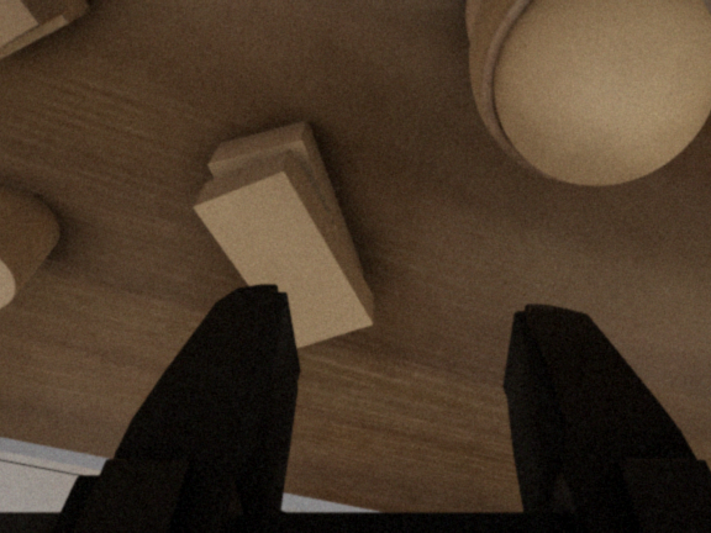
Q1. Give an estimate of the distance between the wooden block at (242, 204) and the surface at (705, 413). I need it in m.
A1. approx. 0.224 meters

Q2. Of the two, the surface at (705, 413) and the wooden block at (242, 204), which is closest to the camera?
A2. the wooden block at (242, 204)

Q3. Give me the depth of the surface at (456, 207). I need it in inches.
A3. approx. 7.9 inches

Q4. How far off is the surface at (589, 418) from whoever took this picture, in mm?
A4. approx. 75 millimeters

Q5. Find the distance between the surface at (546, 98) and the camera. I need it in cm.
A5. approx. 10.2 centimeters

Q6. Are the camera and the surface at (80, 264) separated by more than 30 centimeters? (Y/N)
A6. N

